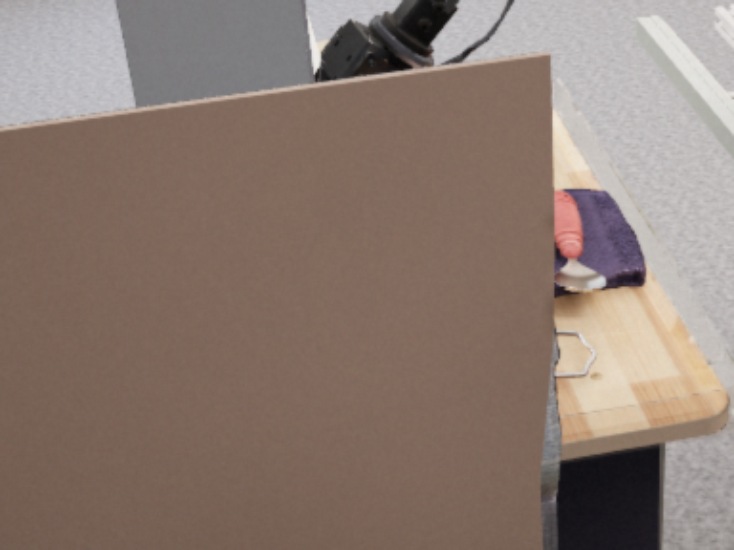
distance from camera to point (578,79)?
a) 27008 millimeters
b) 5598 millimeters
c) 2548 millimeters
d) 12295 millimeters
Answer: c) 2548 millimeters
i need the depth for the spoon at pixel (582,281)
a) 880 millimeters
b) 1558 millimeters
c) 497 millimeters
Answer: a) 880 millimeters
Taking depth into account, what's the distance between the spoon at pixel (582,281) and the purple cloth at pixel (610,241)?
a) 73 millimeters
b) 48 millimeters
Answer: b) 48 millimeters
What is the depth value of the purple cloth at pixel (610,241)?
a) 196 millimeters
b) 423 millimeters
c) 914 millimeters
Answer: c) 914 millimeters
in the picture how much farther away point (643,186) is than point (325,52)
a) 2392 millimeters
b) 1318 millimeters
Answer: b) 1318 millimeters
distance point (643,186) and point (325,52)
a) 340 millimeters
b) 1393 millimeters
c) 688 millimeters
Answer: b) 1393 millimeters
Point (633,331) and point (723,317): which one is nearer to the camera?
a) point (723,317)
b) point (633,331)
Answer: b) point (633,331)
